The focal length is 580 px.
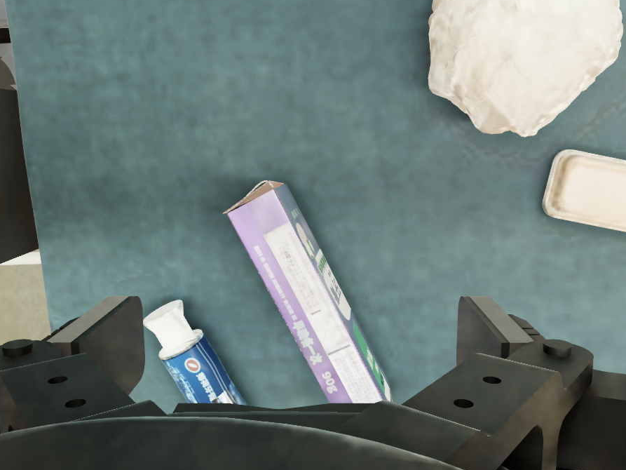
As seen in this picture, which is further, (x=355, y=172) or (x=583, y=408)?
(x=355, y=172)

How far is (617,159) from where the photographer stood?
1.388ft

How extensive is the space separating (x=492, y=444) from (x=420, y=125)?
0.39 m

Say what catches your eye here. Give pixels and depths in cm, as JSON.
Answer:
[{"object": "long case", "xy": [577, 199], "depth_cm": 41.2}, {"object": "purple toothpaste box", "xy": [270, 214], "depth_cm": 39.2}]

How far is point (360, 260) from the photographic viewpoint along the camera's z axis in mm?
451

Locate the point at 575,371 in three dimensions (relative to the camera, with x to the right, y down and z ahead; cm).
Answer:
(4.3, 2.2, 9.4)

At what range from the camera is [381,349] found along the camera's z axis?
18.24 inches

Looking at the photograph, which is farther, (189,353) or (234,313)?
(234,313)

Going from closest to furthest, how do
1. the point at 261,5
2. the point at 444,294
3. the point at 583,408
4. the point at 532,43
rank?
1. the point at 583,408
2. the point at 532,43
3. the point at 261,5
4. the point at 444,294

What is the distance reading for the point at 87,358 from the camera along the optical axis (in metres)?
0.09

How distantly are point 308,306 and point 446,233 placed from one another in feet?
0.41

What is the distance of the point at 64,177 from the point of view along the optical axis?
0.45 metres

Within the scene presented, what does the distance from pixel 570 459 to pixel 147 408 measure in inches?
2.91

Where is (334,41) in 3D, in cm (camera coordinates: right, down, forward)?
(1.6, -14.0, 42.3)

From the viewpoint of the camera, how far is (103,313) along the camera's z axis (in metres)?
0.13

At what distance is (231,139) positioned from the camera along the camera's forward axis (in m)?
0.44

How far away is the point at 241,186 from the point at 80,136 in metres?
0.12

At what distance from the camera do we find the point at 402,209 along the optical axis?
1.453 feet
